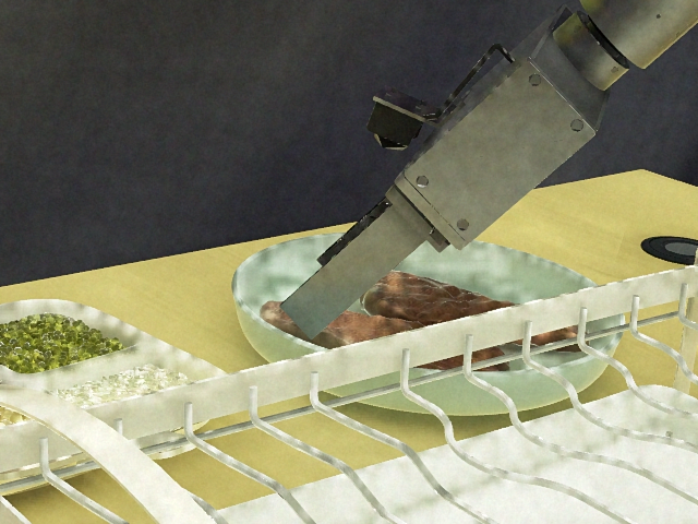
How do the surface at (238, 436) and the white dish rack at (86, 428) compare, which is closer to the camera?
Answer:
Pretty sure it's the white dish rack at (86, 428).
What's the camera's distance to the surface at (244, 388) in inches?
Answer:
Estimated at 21.9 in.
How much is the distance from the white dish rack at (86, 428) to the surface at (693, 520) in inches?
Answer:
About 13.5 in.
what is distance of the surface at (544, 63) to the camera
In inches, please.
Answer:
25.9 in.
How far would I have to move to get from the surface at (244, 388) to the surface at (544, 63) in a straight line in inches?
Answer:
It comes to 8.2 in.
